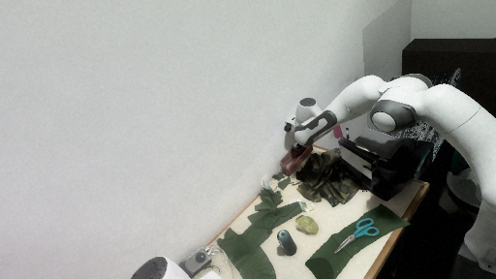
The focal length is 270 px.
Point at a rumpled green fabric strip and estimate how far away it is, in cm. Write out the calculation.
Pixel: (255, 232)
Opposite edges: (246, 236), (295, 202)
Size in pixels = √((295 - 246)² + (236 - 202)²) = 60 px
Physical size ≈ 27.3 cm
Depth = focal length × physical size / size in pixels = 270 × 27.3 / 60 = 122.8 cm
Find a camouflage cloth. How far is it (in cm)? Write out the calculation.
Pixel: (318, 173)
Opposite edges: (303, 197), (344, 169)
Size in pixels = √((344 - 303)² + (197 - 169)²) = 50 px
Physical size ≈ 24.4 cm
Depth = focal length × physical size / size in pixels = 270 × 24.4 / 50 = 131.8 cm
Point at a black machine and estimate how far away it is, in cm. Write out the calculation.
Pixel: (369, 146)
Opposite edges: (339, 136), (394, 153)
Size in pixels = √((394 - 339)² + (153 - 136)²) = 58 px
Physical size ≈ 25.4 cm
Depth = focal length × physical size / size in pixels = 270 × 25.4 / 58 = 118.2 cm
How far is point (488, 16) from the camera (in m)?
1.707
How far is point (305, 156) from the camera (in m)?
1.461
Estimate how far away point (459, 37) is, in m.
1.878
